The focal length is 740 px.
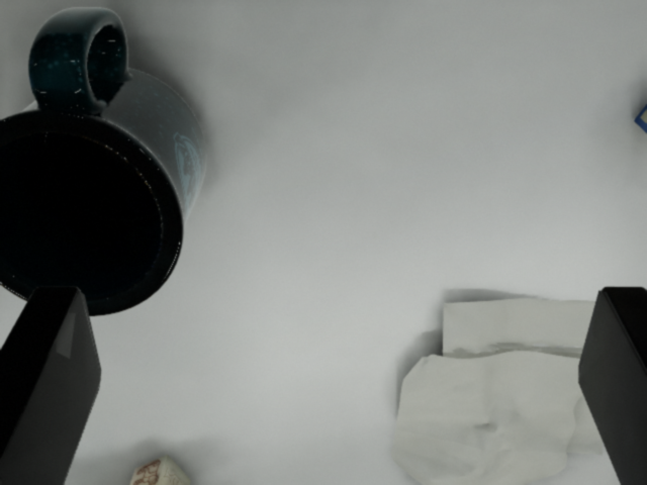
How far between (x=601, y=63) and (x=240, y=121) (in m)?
0.19

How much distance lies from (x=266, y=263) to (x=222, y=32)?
138 mm

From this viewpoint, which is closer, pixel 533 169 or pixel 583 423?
pixel 533 169

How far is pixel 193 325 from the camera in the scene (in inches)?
18.50

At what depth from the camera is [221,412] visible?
0.50 m

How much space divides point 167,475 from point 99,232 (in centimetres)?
19.7

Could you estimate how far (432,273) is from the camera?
44.5cm

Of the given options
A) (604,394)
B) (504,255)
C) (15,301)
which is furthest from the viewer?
(15,301)

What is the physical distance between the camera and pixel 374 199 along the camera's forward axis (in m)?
0.42

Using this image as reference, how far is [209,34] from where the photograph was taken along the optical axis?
38.2 centimetres

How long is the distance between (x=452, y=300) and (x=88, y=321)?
0.35 m

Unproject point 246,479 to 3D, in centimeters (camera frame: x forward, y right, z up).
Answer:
(53.3, -5.6, -17.1)

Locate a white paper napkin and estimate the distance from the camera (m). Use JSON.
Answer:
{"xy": [500, 441], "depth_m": 0.489}

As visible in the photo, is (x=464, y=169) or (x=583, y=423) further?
(x=583, y=423)

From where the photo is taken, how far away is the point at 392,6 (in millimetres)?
372

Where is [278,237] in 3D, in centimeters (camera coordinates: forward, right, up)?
(43.7, -2.7, 0.3)

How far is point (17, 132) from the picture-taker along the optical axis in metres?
0.31

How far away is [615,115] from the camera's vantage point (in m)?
0.40
